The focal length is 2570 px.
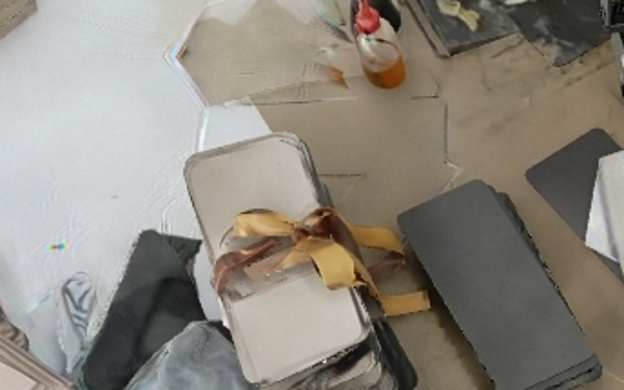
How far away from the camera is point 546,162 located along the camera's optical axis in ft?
9.962

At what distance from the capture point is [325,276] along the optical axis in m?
2.751

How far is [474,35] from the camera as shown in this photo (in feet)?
10.361

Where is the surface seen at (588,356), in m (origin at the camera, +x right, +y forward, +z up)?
(0.303, 2.805, -0.177)

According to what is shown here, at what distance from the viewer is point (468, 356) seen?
9.491 feet

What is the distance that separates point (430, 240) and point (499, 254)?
8.3cm

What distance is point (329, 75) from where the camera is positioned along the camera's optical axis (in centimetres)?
316.7

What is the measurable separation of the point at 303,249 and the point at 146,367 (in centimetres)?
24.3

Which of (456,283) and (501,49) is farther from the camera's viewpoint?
(501,49)

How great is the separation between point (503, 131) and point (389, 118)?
0.142 meters

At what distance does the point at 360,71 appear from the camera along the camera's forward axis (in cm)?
316.4

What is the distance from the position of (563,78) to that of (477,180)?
0.718 feet

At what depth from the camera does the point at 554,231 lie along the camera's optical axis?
2.980 m

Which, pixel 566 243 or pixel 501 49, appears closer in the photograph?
pixel 566 243

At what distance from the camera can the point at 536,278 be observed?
287.9 centimetres

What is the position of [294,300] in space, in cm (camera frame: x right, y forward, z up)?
(-1.9, 277.6, -11.4)
